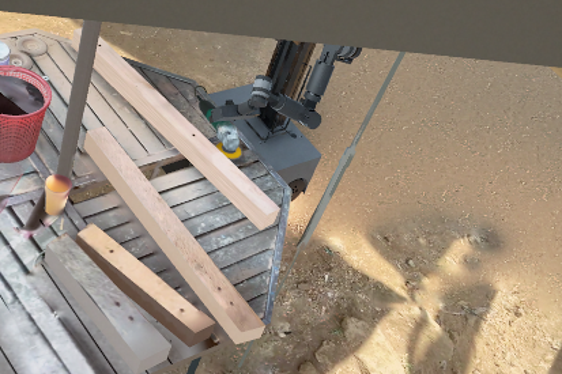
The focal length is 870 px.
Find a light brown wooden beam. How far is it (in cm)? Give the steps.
Location: (161, 298)
Edges: (77, 233), (207, 338)
Size in pixels = sqrt((207 - 77)^2 + (338 - 233)^2) = 167 px
Actual size: about 51.3 cm
Distance from the camera = focal length * actual size / size in pixels = 870 * 51.3 / 167 = 267.3 cm
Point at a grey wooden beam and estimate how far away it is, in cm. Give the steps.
Location: (90, 282)
Edges: (47, 244), (157, 364)
Size in pixels = sqrt((157 - 47)^2 + (364 - 244)^2) = 163 px
Actual size: about 49.6 cm
Distance from the camera = focal length * actual size / size in pixels = 870 * 49.6 / 163 = 264.7 cm
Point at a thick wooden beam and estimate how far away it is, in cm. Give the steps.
Location: (119, 165)
Edges: (159, 246), (184, 225)
Size in pixels = sqrt((184 - 159)^2 + (246 - 225)^2) = 33 px
Actual size: about 10.4 cm
Distance from the camera = focal length * actual size / size in pixels = 870 * 10.4 / 33 = 274.2 cm
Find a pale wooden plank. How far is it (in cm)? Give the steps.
Location: (246, 196)
Edges: (172, 144), (191, 124)
Size in pixels = sqrt((191 - 172)^2 + (144 - 124)^2) = 28 px
Actual size: about 10.1 cm
Distance from the camera = focal length * actual size / size in pixels = 870 * 10.1 / 28 = 313.8 cm
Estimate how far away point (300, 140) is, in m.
4.08
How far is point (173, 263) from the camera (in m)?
2.80
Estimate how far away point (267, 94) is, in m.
3.04
